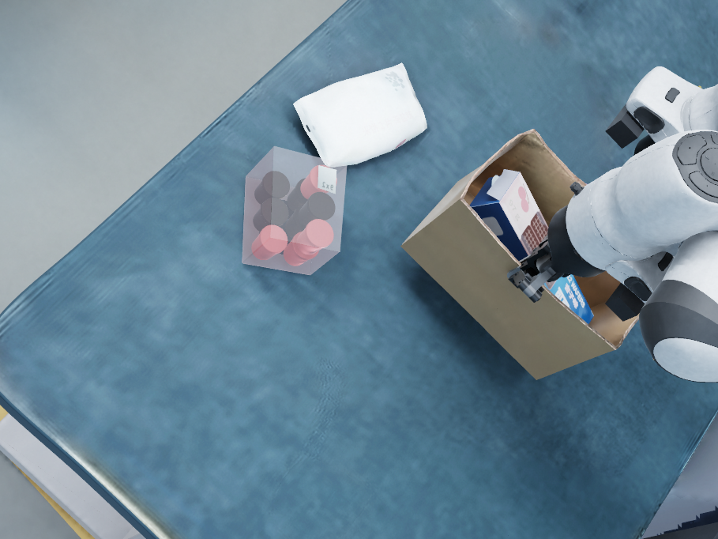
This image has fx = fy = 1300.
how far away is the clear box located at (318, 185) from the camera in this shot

144 cm

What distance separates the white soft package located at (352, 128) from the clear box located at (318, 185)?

13 cm

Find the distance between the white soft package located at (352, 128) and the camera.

154 cm

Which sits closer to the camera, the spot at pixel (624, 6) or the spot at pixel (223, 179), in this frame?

The spot at pixel (223, 179)

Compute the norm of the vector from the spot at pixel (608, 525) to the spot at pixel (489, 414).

20 cm

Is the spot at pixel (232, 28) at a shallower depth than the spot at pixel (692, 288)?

No

